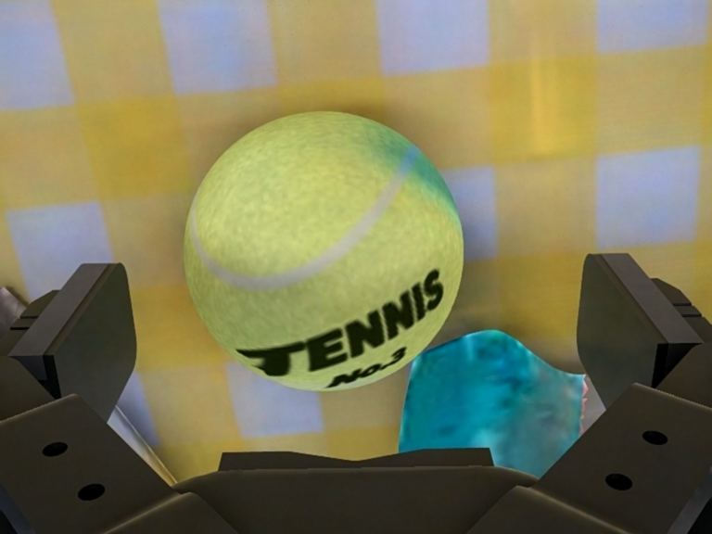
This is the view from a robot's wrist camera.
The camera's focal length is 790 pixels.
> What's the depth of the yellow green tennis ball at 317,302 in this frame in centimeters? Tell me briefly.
About 15.7cm.
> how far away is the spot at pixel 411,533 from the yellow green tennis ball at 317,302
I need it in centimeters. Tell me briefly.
It's about 8.4cm.
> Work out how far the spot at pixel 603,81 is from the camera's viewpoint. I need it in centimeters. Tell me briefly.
Close to 20.6cm.
